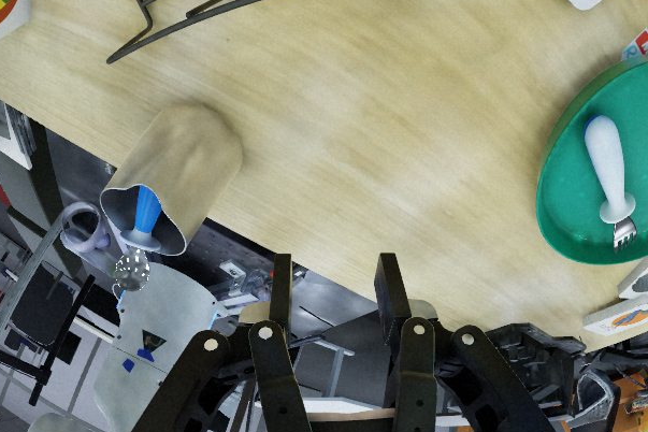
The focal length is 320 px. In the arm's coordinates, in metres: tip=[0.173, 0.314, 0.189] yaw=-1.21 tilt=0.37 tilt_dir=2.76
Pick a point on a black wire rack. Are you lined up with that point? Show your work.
Black wire rack: pixel (224, 9)
Going straight down, the gripper lands at: (361, 145)
Error right in the picture ~ -0.057 m
Error up in the picture ~ 0.101 m
Picture right, in the arm's axes = (cos(yaw), sin(yaw)) = (cos(-1.21), sin(-1.21)) = (0.353, -0.936)
Picture up, in the arm's axes = (-sin(yaw), cos(yaw)) = (0.936, 0.353)
Move = error right * picture right + error up * picture up = -0.057 * (0.353, -0.936) + 0.101 * (0.936, 0.353) = (0.074, 0.089) m
Target = tip + move = (0.173, 0.314) + (0.074, 0.089) = (0.247, 0.403) m
Distance to move = sqrt(0.074**2 + 0.089**2) = 0.116 m
Lined up (within 0.02 m)? 0.116 >= 0.02, so no
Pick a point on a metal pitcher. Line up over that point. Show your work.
Metal pitcher: pixel (199, 169)
Going straight down, the gripper lands at: (361, 145)
Error right in the picture ~ -0.095 m
Error up in the picture ~ 0.000 m
Picture right, in the arm's axes = (cos(yaw), sin(yaw)) = (cos(-1.21), sin(-1.21)) = (0.353, -0.936)
Picture up, in the arm's axes = (-sin(yaw), cos(yaw)) = (0.936, 0.353)
Move = error right * picture right + error up * picture up = -0.095 * (0.353, -0.936) + 0.000 * (0.936, 0.353) = (-0.034, 0.089) m
Target = tip + move = (0.173, 0.314) + (-0.034, 0.089) = (0.139, 0.403) m
Distance to move = sqrt((-0.034)**2 + 0.089**2) = 0.095 m
Lined up already (within 0.02 m)? 0.095 >= 0.02, so no
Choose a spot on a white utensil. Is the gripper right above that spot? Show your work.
White utensil: pixel (605, 133)
Going straight down, the gripper lands at: (361, 145)
Error right in the picture ~ 0.138 m
Error up in the picture ~ 0.071 m
Picture right, in the arm's axes = (cos(yaw), sin(yaw)) = (cos(-1.21), sin(-1.21)) = (0.353, -0.936)
Picture up, in the arm's axes = (-sin(yaw), cos(yaw)) = (0.936, 0.353)
Move = error right * picture right + error up * picture up = 0.138 * (0.353, -0.936) + 0.071 * (0.936, 0.353) = (0.115, -0.104) m
Target = tip + move = (0.173, 0.314) + (0.115, -0.104) = (0.288, 0.210) m
Distance to move = sqrt(0.115**2 + (-0.104)**2) = 0.155 m
Lined up (within 0.02 m)? 0.155 >= 0.02, so no
